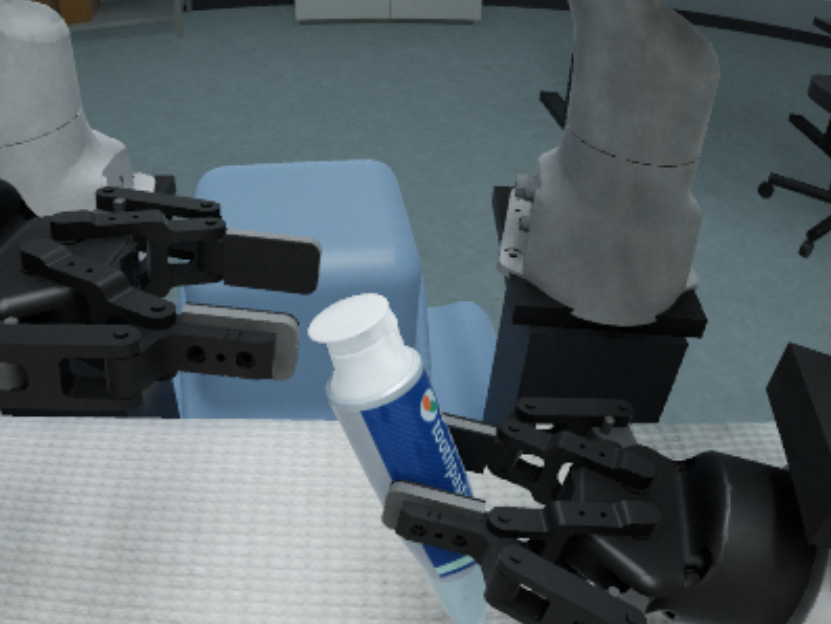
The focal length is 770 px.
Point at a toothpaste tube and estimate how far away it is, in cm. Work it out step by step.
Pixel: (365, 403)
Edges: (342, 299), (415, 481)
Apparent size = √((415 − 342)² + (481 − 299)²) = 196 px
Physical size ≈ 7.4 cm
Distance from the camera = focal length × physical size ÷ apparent size = 770 × 7.4 ÷ 196 = 29.1 cm
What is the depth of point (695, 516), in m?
0.288
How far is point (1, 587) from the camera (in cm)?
43.4
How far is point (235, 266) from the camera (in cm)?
29.8
